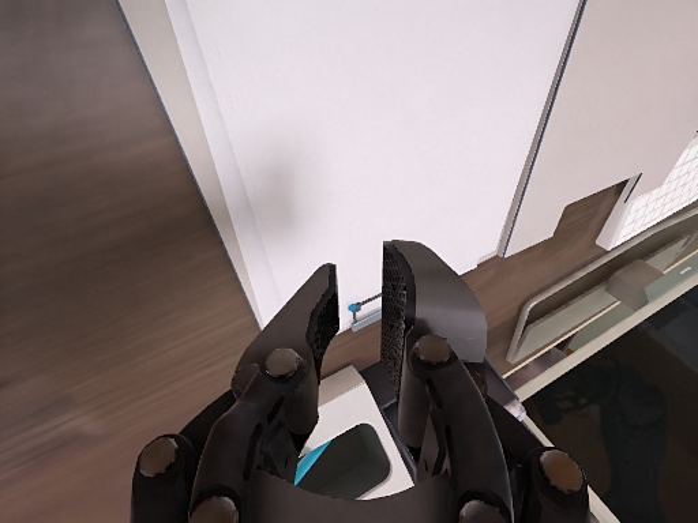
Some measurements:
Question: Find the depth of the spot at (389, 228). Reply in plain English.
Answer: The camera's distance to the spot at (389, 228) comes out to 24.7 cm.

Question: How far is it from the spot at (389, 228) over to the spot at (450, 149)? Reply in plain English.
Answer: The direct distance between the spot at (389, 228) and the spot at (450, 149) works out to 6.5 cm.

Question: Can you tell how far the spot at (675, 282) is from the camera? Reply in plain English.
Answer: The depth at the spot at (675, 282) is 49.4 cm.

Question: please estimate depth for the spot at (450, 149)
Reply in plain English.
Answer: The camera is separated from the spot at (450, 149) by 23.0 cm.

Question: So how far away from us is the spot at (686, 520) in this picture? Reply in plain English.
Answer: The spot at (686, 520) has a depth from the camera of 31.5 cm.

